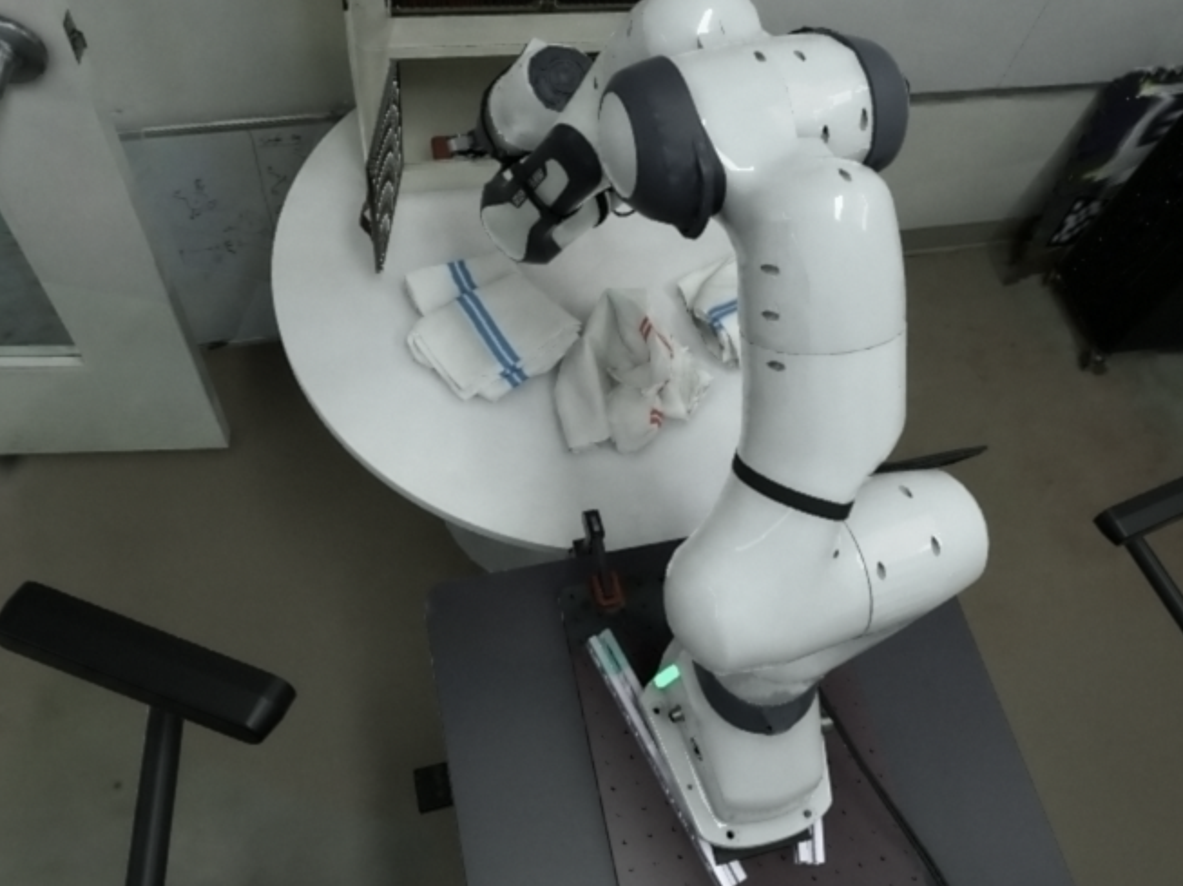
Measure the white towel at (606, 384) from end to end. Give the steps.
Real size ≈ 19.3 cm
Edge pixels: (561, 418), (672, 335)
Size in pixels = √((672 − 561)² + (418 − 335)²) = 139 px
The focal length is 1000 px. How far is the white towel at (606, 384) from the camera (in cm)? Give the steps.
Depth = focal length × real size ÷ size in pixels = 1000 × 19.3 ÷ 139 = 138.8 cm
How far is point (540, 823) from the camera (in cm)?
98.2
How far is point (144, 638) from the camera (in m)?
0.574
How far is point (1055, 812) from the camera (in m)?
1.927
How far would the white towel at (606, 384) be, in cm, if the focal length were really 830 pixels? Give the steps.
Depth = focal length × real size ÷ size in pixels = 830 × 19.3 ÷ 139 = 115.2 cm
